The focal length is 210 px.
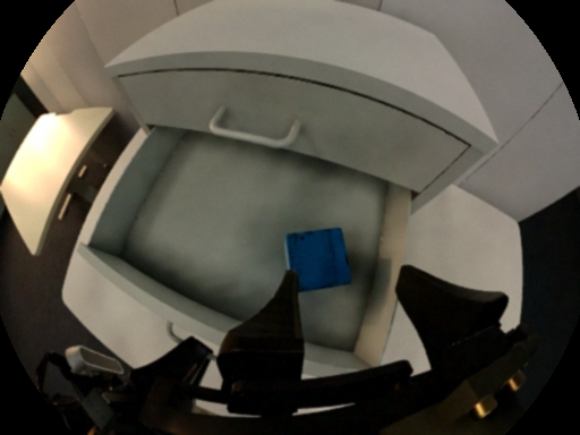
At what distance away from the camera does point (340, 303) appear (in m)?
0.203

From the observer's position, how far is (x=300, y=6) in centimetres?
15.9

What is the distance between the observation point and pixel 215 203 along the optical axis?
0.238 meters

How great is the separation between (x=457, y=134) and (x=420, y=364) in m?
0.468

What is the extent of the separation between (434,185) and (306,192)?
0.143 metres

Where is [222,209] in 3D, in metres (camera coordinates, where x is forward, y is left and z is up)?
(0.236, 0.078, 0.010)

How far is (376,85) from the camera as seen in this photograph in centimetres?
9.9

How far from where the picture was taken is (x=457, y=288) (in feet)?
0.255

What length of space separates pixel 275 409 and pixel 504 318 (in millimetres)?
748

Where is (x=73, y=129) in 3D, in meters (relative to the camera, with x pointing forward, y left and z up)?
(0.556, 1.039, 0.421)

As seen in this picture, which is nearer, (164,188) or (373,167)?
(373,167)

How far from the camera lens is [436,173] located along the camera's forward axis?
0.143m

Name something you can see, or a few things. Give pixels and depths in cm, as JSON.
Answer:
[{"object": "blue block", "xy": [330, 258], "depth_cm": 16.9}]

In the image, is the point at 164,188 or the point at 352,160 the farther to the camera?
the point at 164,188

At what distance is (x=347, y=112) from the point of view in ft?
0.415

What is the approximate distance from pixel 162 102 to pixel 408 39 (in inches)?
10.27

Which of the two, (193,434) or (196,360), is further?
(196,360)

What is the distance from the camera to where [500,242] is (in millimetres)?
426
